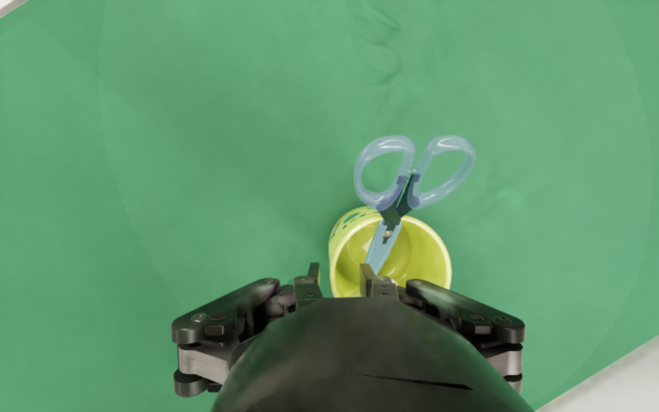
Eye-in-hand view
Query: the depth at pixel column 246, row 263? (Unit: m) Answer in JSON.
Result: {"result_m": 0.289}
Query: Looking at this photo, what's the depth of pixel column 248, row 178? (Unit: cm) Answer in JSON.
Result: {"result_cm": 28.2}
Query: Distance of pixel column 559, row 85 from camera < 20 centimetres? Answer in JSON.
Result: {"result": false}
